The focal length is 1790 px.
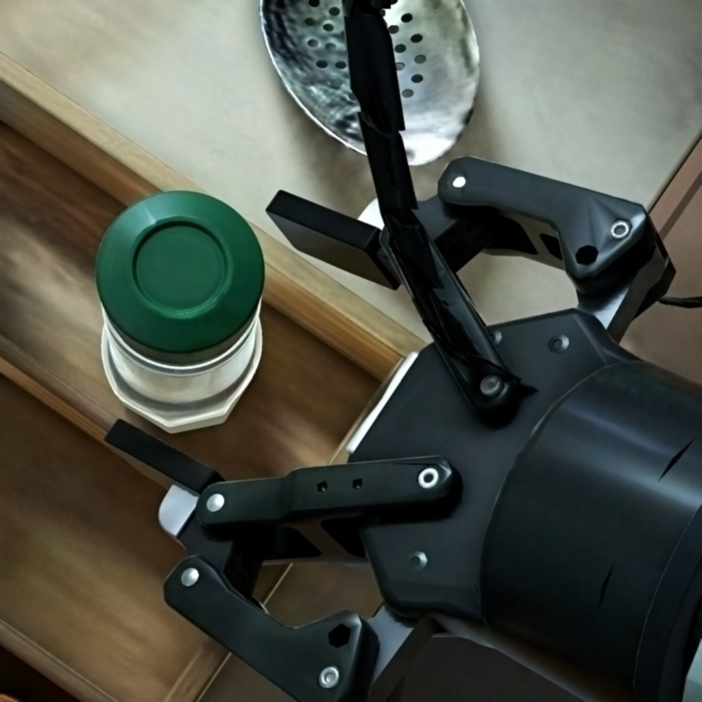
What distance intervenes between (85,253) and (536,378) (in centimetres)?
18.7

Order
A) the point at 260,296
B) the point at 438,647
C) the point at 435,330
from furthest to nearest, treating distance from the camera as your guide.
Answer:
the point at 438,647
the point at 260,296
the point at 435,330

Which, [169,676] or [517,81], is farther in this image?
[517,81]

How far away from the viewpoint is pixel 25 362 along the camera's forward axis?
0.501m

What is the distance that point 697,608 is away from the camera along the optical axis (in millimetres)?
354

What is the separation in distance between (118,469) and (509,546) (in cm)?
19.1

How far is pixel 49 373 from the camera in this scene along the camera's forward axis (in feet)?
1.644

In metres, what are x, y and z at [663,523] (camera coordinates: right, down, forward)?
(0.062, 0.034, 0.356)

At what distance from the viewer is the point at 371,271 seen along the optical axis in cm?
46.7

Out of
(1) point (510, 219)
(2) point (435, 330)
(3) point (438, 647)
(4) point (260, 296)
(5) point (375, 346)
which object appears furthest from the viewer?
(3) point (438, 647)

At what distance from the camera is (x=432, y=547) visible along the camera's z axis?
40.3cm

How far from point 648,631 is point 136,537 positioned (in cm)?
21.7

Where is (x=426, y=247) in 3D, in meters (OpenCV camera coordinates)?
(0.016, -0.023, 0.388)

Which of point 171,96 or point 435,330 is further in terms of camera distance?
point 171,96

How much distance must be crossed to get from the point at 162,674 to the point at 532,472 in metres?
0.190

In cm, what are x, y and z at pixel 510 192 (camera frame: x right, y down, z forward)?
(3.9, -3.9, 44.0)

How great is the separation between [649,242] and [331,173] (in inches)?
6.61

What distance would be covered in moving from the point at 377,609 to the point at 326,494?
0.137 metres

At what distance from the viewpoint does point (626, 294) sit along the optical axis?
424 mm

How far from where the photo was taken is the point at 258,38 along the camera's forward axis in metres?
0.577

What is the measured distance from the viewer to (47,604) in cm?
52.5

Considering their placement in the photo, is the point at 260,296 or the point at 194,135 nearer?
the point at 260,296

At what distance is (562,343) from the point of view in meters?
0.415
